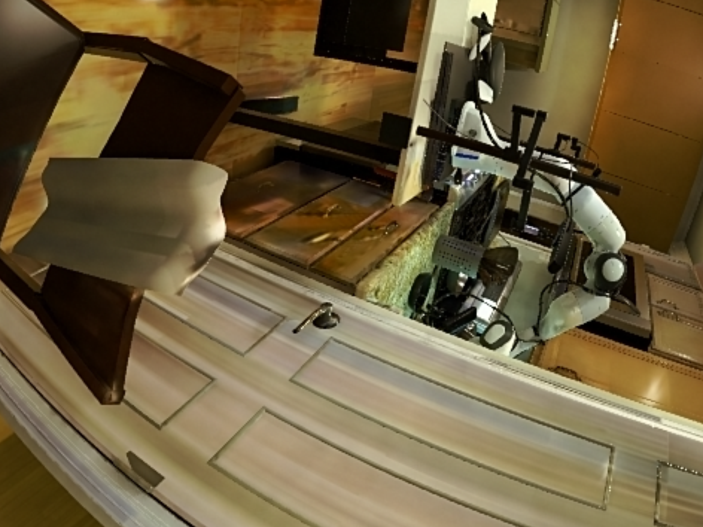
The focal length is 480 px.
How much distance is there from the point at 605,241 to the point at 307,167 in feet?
4.09

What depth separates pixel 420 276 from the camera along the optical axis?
164.8 centimetres

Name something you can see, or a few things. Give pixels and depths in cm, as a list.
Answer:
- draped cloth (100,234): 56.1 cm

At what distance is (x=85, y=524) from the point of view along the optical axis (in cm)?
176.0

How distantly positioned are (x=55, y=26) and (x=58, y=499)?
1826 mm

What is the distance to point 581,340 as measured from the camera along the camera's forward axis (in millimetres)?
1689

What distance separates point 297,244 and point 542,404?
83.9 centimetres

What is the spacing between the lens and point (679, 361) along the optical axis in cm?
161.2

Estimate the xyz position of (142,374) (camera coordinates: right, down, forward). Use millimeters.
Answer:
(-415, 225, 882)

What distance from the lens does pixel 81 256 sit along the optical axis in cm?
54.3

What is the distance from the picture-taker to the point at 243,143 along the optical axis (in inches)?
78.17

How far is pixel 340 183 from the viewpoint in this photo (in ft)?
6.30

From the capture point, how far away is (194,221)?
0.53 m

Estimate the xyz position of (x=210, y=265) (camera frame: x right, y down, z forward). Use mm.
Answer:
(-370, 8, 1230)

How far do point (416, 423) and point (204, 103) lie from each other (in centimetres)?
65.5

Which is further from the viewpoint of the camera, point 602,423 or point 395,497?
point 602,423

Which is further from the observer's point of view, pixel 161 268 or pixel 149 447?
pixel 149 447

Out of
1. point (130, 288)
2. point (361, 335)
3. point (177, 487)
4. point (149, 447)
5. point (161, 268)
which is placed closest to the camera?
point (161, 268)
